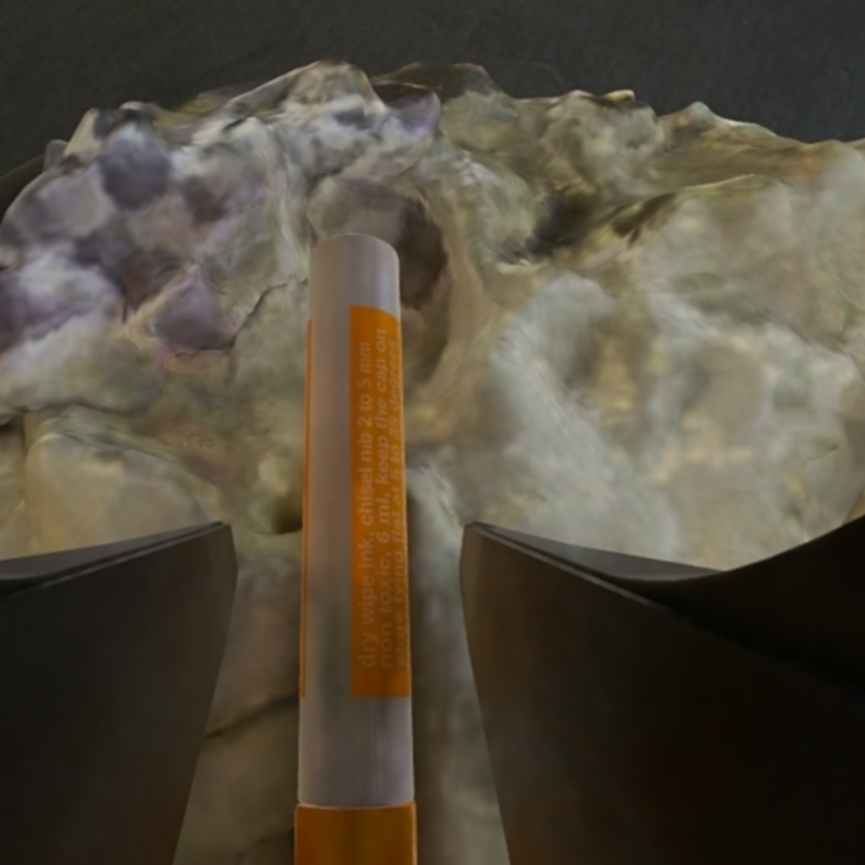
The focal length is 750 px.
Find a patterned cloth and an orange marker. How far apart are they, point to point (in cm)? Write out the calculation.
Patterned cloth: pixel (183, 213), depth ≈ 18.1 cm
Orange marker: pixel (365, 727), depth ≈ 10.4 cm
Gap in the image plane ≈ 10.5 cm
Depth gap = 18.1 − 10.4 = 7.7 cm
Distance = √(gap in the image plane² + depth gap²) = √(10.5² + 7.7²) = 13.0 cm
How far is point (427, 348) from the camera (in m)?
0.201
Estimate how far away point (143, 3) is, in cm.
123.7
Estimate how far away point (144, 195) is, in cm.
18.2
